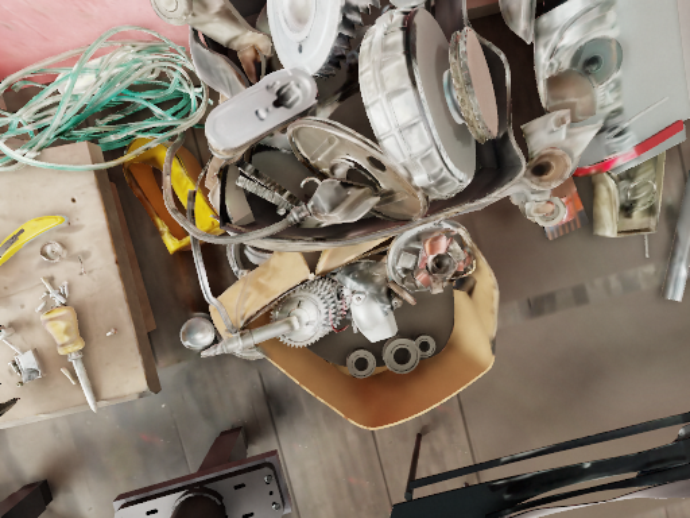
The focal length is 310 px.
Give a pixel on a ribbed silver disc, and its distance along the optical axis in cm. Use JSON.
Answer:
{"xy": [418, 64], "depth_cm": 23.6}

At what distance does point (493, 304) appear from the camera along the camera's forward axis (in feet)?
1.284

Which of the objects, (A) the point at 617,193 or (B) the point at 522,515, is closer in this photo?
(B) the point at 522,515

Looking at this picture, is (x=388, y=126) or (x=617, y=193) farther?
(x=617, y=193)

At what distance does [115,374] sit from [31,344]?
4.44 inches

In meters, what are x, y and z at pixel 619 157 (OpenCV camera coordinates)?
(0.405, -0.150, 0.459)

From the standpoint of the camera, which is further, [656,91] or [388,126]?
[656,91]

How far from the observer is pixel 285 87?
308mm

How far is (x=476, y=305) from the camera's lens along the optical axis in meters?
0.430

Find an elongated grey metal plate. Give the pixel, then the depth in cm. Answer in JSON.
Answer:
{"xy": [254, 118], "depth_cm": 30.4}

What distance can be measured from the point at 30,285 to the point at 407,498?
547mm

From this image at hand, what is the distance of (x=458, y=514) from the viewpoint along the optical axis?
13.96 inches

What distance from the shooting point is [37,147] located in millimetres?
394

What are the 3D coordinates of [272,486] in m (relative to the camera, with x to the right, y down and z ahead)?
(-0.091, 0.287, 0.393)

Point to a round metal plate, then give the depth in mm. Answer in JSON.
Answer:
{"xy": [328, 142], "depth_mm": 284}

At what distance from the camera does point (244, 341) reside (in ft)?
1.311

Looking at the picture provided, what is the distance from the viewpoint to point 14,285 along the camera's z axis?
0.406 meters

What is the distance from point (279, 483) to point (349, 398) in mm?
139

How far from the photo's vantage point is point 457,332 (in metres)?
0.486

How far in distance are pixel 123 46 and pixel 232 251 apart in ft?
1.015
